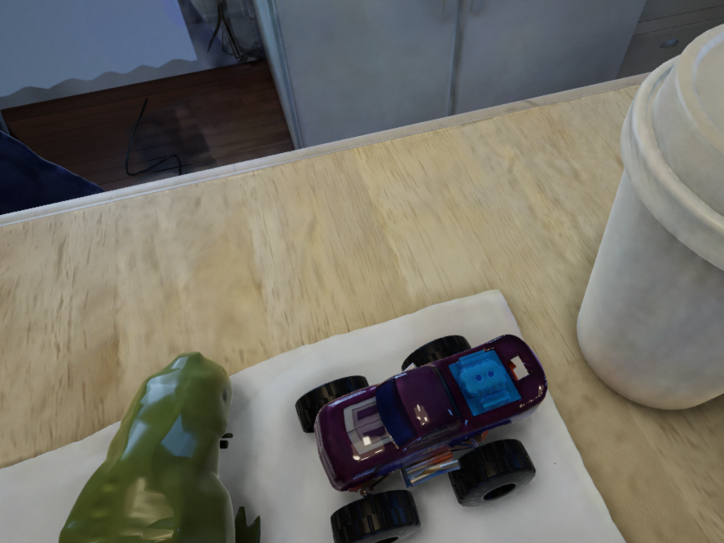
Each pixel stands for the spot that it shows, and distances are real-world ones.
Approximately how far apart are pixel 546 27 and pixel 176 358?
1.356 m

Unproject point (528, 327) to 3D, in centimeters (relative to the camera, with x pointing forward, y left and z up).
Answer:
(22.2, -7.2, -2.4)

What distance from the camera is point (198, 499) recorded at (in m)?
0.142

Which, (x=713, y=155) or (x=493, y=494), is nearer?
(x=713, y=155)

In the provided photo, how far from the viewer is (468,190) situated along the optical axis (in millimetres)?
269

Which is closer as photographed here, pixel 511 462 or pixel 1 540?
pixel 511 462

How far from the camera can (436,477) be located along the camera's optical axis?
0.186 meters

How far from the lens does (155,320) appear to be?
23.4 cm

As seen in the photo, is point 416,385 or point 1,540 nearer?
point 416,385

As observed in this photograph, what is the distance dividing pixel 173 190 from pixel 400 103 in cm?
113.4

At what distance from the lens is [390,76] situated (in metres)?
1.251

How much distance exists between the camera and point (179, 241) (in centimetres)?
25.9

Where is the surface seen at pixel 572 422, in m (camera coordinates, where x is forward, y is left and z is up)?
(0.197, -0.081, -0.058)

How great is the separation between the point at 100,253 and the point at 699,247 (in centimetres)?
24.8

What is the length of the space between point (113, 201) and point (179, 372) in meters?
0.148

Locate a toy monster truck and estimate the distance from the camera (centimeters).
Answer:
[354,428], 15.4 centimeters

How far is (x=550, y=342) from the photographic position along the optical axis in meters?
0.217

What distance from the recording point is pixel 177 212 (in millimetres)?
270
